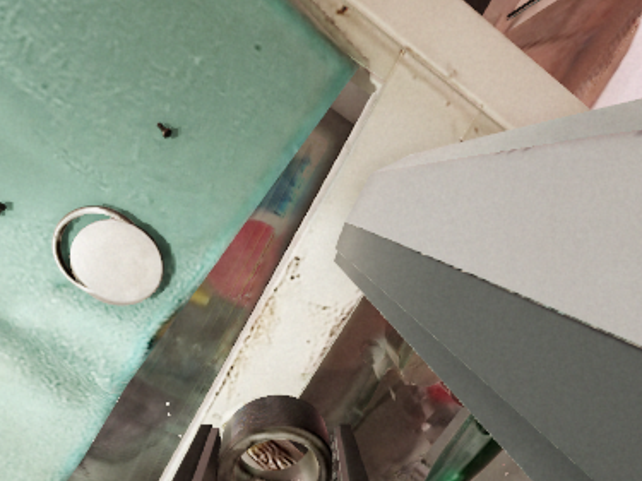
straight-line distance point 132,136 to the silver metal disc @ 129,250: 1.9 inches.
the silver metal disc @ 129,250 or the grey ring @ 237,478 farther away: The silver metal disc.
camera-to-green screwdriver @ 475,451 distance: 6.5 inches.
closer to viewer point 576,72 vs point 132,136: Point 132,136.
